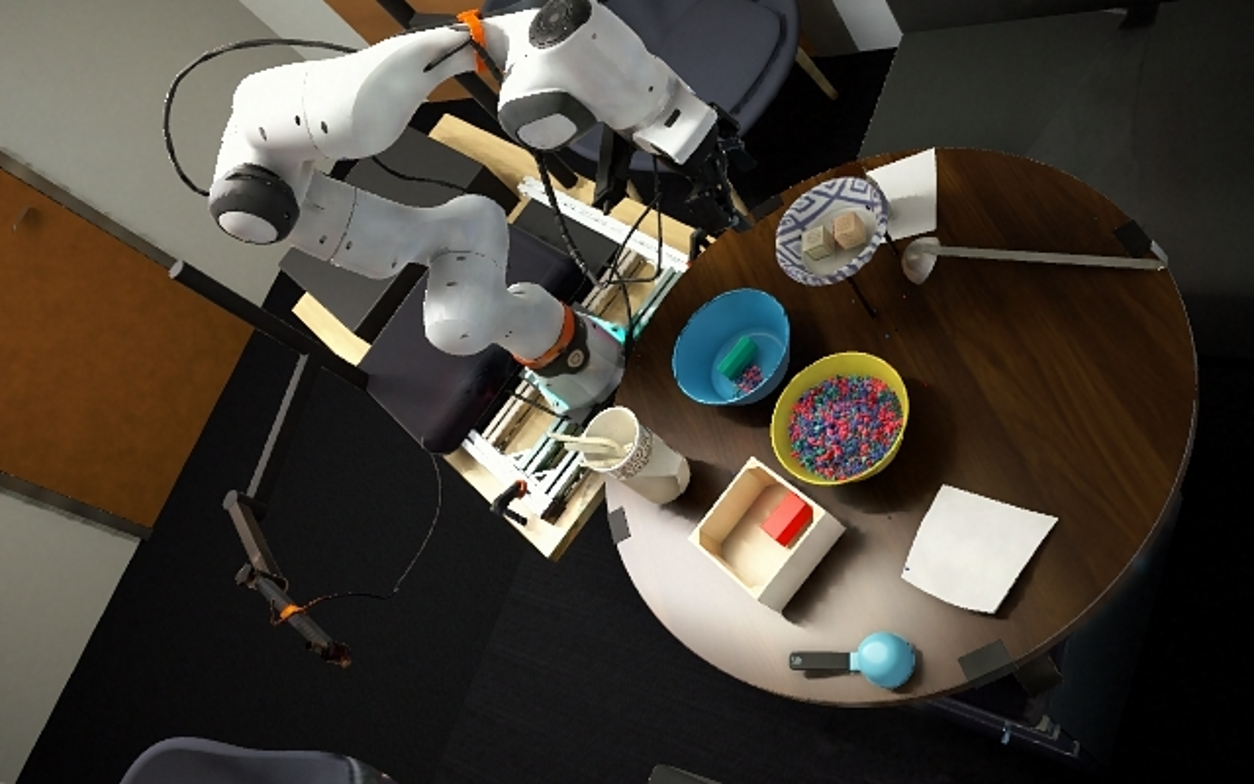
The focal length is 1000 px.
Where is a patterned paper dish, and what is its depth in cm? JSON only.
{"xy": [790, 253], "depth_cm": 129.5}
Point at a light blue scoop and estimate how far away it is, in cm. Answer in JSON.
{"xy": [870, 659], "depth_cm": 109.1}
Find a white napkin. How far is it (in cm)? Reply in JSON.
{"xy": [968, 545], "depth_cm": 111.8}
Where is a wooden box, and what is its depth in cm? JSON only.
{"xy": [784, 569], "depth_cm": 117.4}
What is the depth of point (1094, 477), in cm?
108.0
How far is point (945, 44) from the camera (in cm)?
236.9
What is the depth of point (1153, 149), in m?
1.944
